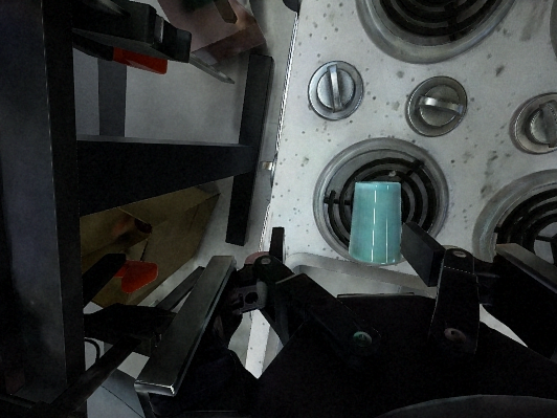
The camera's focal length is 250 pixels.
Next, the distance between the light teal cup located at 376,243 and the stove knob located at 438,97. Use inches.
approximately 5.6 inches
Could you estimate how far the light teal cup located at 376,243 is from the camera? Use inches.
approximately 8.1 inches
Which is the far one, the surface at 73,326 or the surface at 3,118?
the surface at 73,326
What's the z-distance of the stove knob located at 438,97 from the camera? Use inches.
approximately 8.6 inches
Is it more than 17 inches from the camera to the surface at 179,114? Return a boolean.
true
